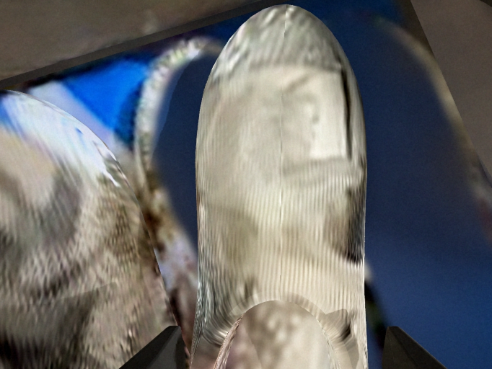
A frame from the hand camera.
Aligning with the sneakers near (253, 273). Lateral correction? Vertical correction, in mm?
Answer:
9 mm left / 11 mm up.
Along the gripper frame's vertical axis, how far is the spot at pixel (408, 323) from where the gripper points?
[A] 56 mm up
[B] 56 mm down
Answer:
[B]
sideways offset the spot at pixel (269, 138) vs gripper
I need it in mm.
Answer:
6 mm left.
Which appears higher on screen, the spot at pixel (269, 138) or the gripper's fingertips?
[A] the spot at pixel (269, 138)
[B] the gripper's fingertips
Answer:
[A]
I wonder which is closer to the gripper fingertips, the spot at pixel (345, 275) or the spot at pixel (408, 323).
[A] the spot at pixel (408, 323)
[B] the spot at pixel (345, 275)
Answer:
[B]
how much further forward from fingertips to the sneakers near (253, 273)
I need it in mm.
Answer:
15 mm.
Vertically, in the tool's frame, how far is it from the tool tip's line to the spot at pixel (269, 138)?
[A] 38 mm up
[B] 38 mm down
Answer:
[A]
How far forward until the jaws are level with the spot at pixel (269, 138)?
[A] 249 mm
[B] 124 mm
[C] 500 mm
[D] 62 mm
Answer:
[D]
